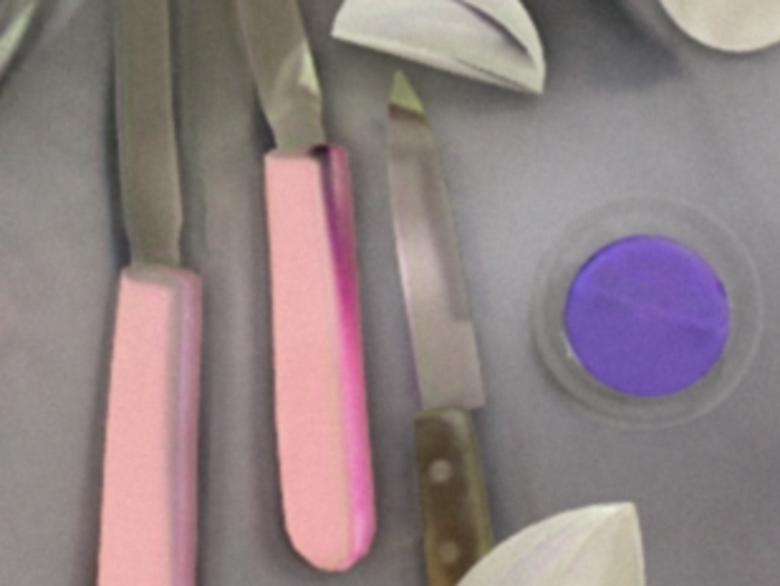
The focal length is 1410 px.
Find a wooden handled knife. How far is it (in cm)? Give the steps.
Pixel: (460, 534)
Edge pixels: (411, 345), (474, 339)
Size in pixels = sqrt((474 - 411)^2 + (345 - 339)^2) = 63 px
Actual size ≈ 1.7 cm
Depth = focal length * actual size / size in pixels = 1410 * 1.7 / 63 = 38.0 cm
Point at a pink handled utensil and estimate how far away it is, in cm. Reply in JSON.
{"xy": [165, 377], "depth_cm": 36.9}
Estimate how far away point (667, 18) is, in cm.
35.9
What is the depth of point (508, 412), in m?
0.374
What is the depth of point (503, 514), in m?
0.376
